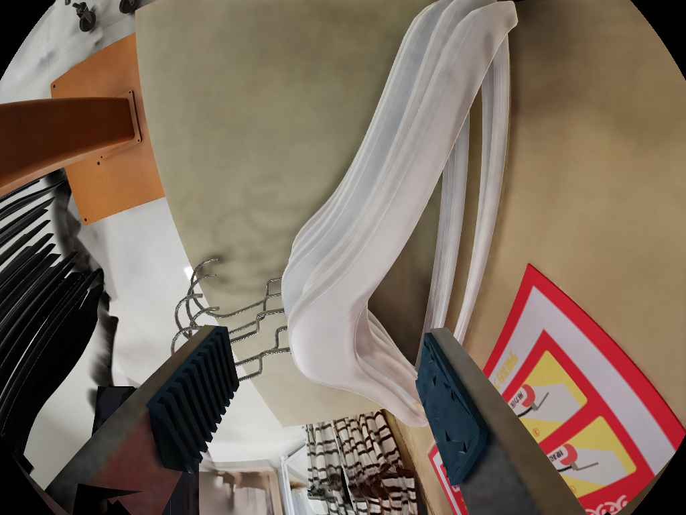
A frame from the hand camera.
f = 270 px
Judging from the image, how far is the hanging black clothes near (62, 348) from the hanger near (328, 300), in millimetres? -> about 1435 mm
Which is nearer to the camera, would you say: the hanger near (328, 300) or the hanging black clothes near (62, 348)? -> the hanger
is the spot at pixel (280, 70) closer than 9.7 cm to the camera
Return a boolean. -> false
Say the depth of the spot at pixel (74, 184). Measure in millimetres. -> about 558 mm
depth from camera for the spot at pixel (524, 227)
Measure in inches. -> about 8.8 in
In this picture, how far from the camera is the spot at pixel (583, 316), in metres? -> about 0.159 m
